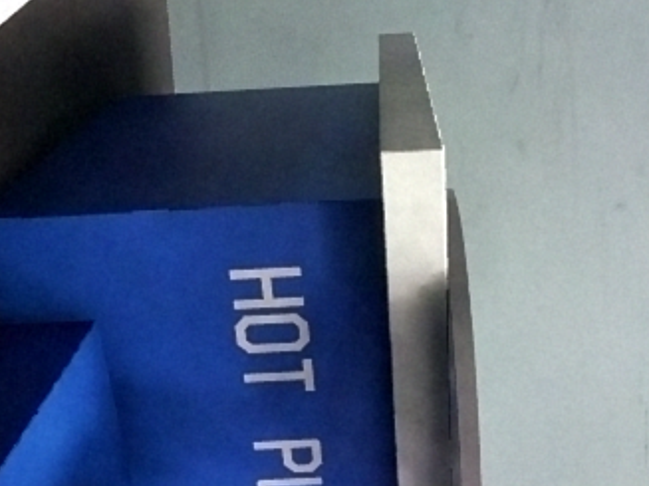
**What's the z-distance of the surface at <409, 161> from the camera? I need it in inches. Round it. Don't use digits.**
seven inches

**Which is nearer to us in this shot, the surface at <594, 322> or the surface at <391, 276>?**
the surface at <391, 276>

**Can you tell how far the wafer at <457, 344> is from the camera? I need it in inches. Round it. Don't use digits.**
seven inches

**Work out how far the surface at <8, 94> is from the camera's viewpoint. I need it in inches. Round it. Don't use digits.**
nine inches

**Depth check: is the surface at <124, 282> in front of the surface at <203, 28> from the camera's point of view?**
yep

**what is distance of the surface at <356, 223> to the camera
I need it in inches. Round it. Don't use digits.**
eight inches

